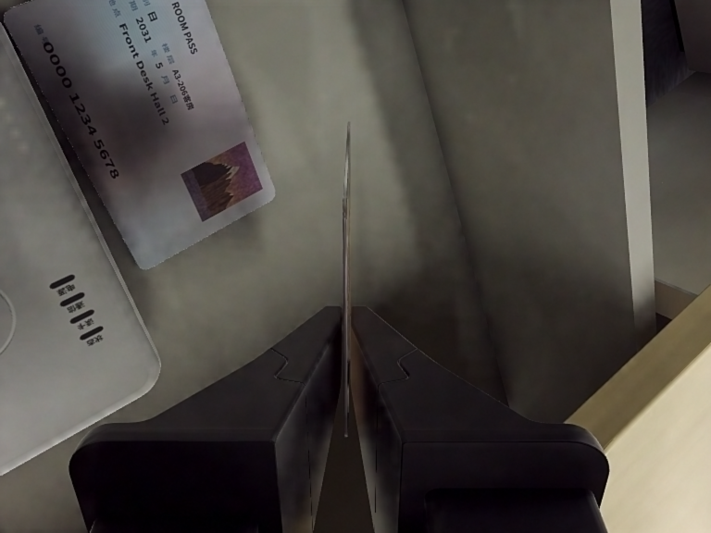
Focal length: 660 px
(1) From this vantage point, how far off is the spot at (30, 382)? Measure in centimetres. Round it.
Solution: 18 centimetres
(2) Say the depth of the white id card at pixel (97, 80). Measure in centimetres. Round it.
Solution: 19 centimetres
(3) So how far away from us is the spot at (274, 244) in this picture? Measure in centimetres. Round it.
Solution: 25 centimetres
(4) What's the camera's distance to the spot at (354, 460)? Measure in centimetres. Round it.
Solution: 32 centimetres
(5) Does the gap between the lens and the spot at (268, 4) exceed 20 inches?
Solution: no
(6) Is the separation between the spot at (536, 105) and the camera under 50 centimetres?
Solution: yes
